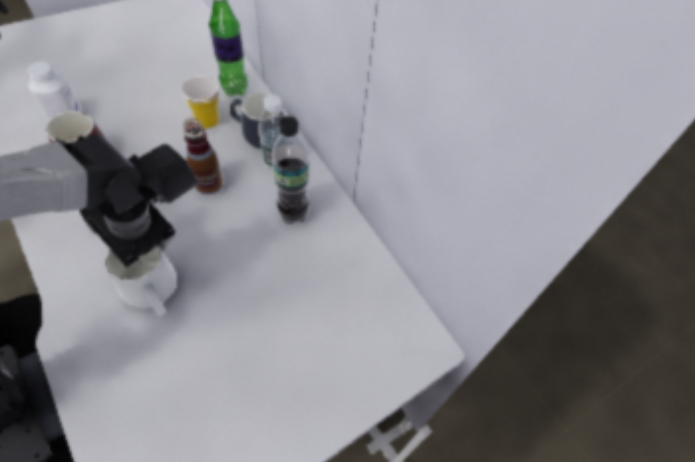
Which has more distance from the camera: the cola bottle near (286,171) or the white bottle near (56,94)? the white bottle
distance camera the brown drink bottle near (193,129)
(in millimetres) 832 millimetres
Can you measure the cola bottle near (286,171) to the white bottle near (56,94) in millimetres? 509 millimetres
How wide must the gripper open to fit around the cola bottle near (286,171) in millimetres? 63 millimetres
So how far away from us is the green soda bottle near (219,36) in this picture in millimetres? 975 millimetres
